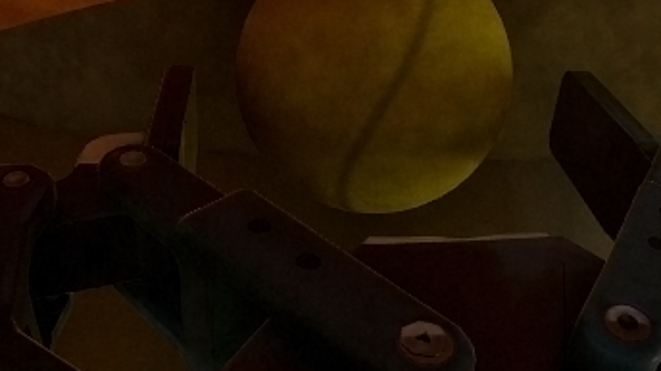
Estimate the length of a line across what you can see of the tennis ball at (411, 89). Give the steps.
Real span ~ 5.9 cm
Opposite edges: (238, 100), (512, 84)
Span in pixels = sqrt((512 - 238)**2 + (100 - 84)**2) = 274 px
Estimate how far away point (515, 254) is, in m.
0.09
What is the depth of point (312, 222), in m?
0.19
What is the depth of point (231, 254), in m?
0.09
